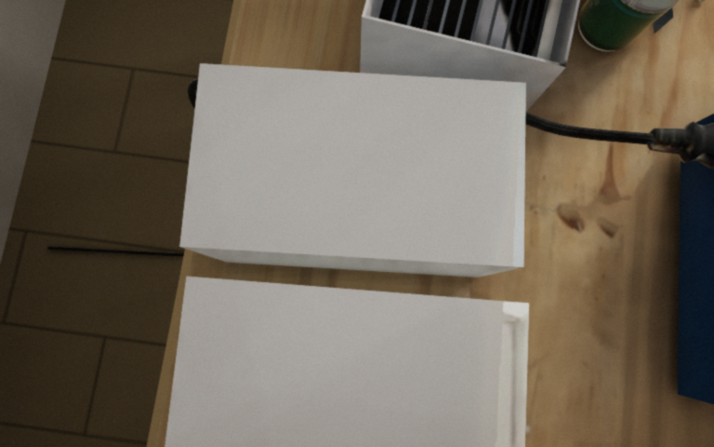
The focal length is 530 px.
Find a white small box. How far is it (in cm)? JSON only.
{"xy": [393, 149], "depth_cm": 26.0}
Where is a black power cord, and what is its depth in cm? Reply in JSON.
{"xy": [561, 129], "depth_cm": 30.6}
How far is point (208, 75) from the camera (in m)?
0.265
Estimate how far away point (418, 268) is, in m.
0.301
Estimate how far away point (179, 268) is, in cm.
117.3
